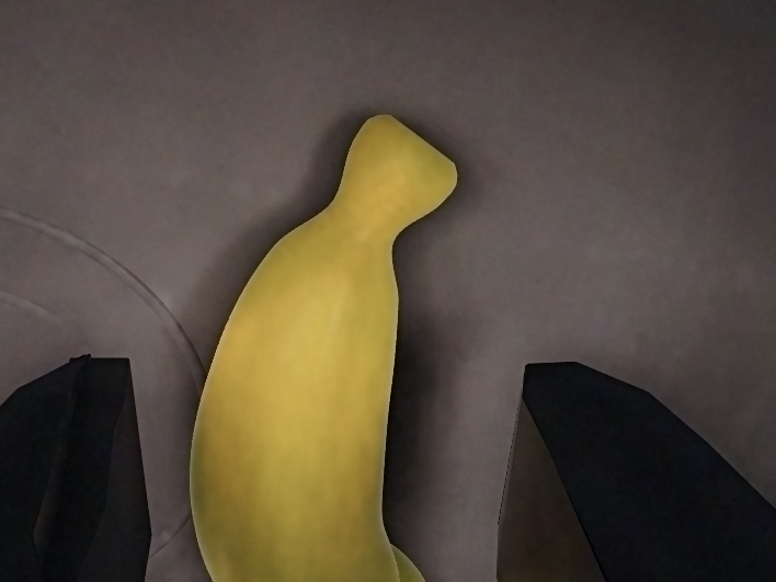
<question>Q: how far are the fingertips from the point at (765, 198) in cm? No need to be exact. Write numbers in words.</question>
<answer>six centimetres</answer>
